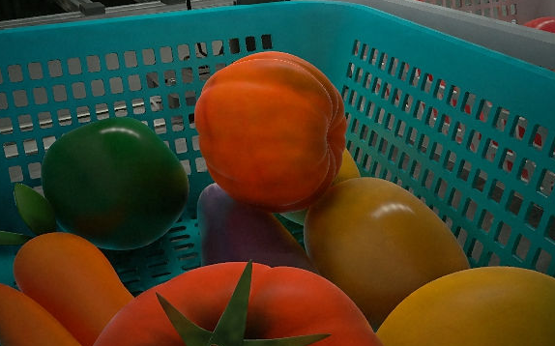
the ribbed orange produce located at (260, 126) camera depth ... 244 millimeters
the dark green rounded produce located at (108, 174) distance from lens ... 282 millimeters
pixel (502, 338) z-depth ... 165 millimeters
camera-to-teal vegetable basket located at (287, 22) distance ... 373 millimeters
